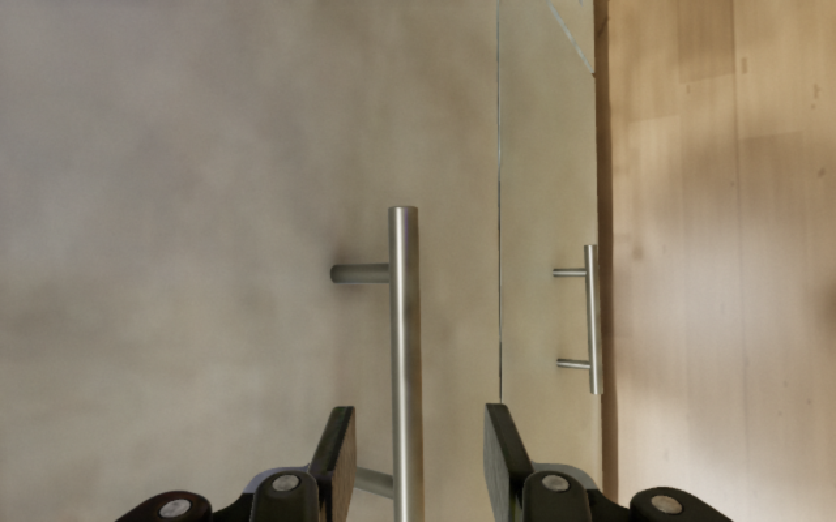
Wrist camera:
left or right from the fingertips to the drawer @ (558,110) ... Right.
the spot at (321,73) distance (gripper tips) ... 139 mm.
Euclidean distance to the spot at (371,85) from fingertips ... 152 mm.
claw alignment to the spot at (567,150) ... Right: 151 mm, then up: 114 mm.
remaining TCP advance to the drawer @ (558,110) ... 346 mm.
axial distance tip to the spot at (567,150) ... 364 mm.
